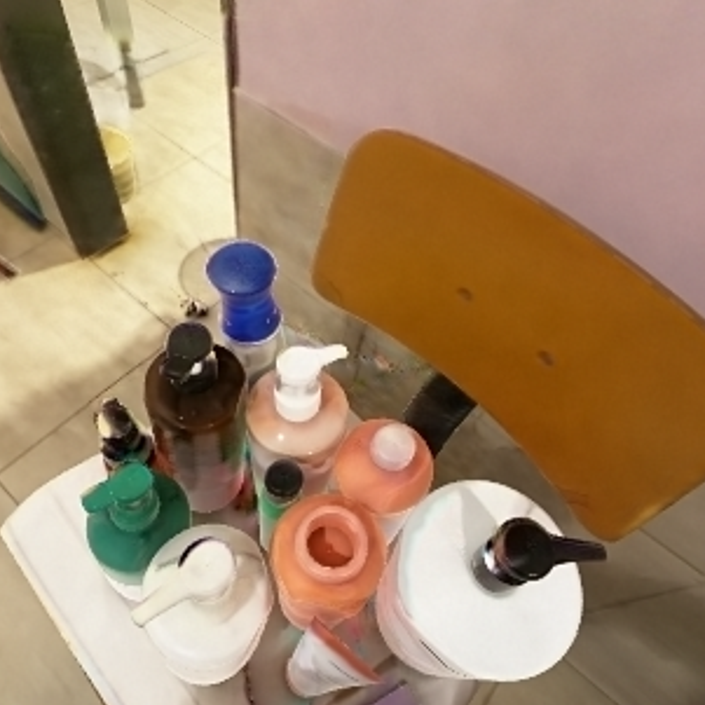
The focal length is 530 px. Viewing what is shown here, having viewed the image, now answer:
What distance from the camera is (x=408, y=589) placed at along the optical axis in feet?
1.055

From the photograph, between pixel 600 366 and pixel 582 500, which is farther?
pixel 582 500

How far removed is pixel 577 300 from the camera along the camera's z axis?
1.316 ft

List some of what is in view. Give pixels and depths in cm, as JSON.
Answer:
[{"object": "orange bottle", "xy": [329, 537], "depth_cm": 36.9}]

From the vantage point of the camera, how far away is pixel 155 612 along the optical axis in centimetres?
28.0

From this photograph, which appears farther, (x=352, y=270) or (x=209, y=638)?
(x=352, y=270)

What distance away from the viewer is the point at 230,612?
1.075 feet

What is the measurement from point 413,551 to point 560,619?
9.2cm

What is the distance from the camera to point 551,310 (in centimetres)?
41.9

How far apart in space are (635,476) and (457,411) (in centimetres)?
19.3

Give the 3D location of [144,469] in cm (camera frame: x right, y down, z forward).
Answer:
(-13.6, 7.5, 33.4)

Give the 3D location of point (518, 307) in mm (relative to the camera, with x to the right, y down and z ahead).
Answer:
(132, -36, 438)

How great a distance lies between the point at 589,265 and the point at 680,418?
0.118 meters

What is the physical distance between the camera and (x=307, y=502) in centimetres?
37.3

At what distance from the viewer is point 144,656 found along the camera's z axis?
0.466m

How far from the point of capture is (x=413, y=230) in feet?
1.490

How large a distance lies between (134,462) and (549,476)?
0.346 m

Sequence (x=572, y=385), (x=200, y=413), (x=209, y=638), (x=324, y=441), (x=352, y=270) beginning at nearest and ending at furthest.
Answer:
(x=209, y=638) → (x=200, y=413) → (x=324, y=441) → (x=572, y=385) → (x=352, y=270)
